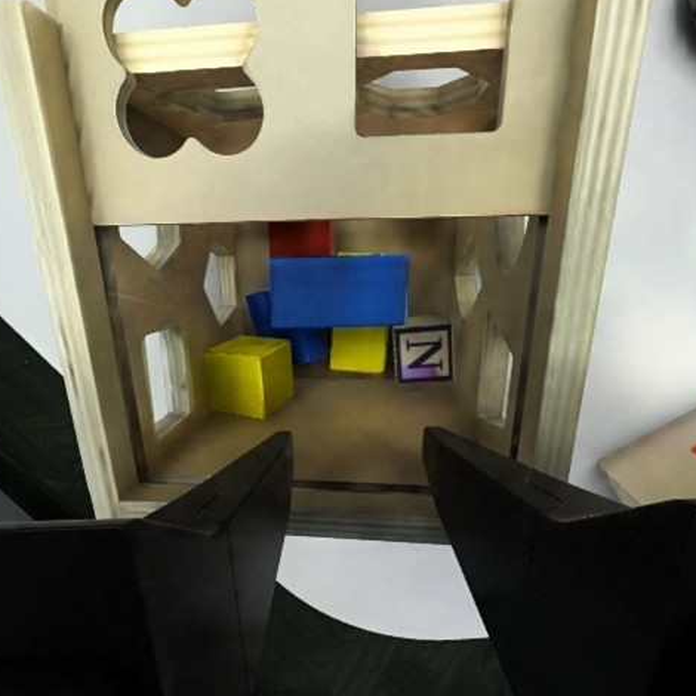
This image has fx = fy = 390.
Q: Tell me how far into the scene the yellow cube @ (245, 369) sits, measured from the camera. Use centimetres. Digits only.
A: 16.9
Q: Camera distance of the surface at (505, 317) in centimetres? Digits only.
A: 12.8
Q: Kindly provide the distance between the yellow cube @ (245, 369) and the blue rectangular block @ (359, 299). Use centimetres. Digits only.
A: 5.8
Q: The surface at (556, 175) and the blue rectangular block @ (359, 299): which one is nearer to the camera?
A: surface at (556, 175)
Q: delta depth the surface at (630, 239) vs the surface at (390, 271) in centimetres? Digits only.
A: 5.8
